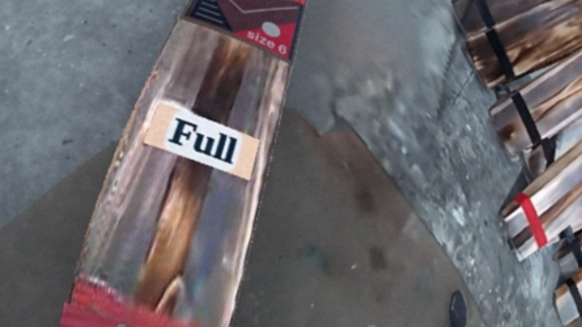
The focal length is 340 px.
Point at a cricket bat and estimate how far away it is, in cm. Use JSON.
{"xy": [181, 147], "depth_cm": 23.3}
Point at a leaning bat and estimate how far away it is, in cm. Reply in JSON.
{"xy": [577, 26], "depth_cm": 37.0}
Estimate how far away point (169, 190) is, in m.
0.22
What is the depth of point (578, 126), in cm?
43.7
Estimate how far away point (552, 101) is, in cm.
42.8
